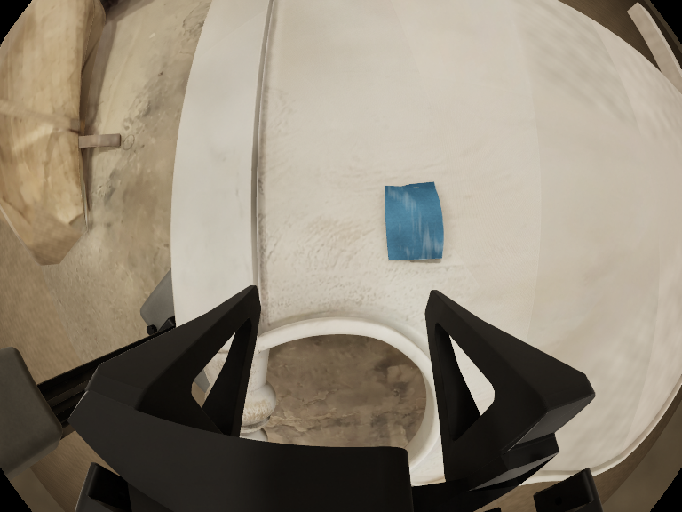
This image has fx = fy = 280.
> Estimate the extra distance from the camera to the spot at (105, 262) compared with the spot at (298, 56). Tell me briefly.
83.2 centimetres, approximately.
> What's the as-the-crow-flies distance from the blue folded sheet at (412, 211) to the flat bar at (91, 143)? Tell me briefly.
My estimate is 172.3 centimetres.
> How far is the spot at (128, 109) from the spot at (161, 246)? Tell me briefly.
Looks like 87.4 centimetres.
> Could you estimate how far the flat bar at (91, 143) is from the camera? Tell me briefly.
Somewhere near 98.8 centimetres.
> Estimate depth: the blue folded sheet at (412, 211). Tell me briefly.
Around 24.9 centimetres.
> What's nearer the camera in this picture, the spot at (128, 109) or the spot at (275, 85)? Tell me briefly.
The spot at (275, 85) is the nearer one.
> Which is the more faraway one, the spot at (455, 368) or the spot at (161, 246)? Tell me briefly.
My answer is the spot at (161, 246).
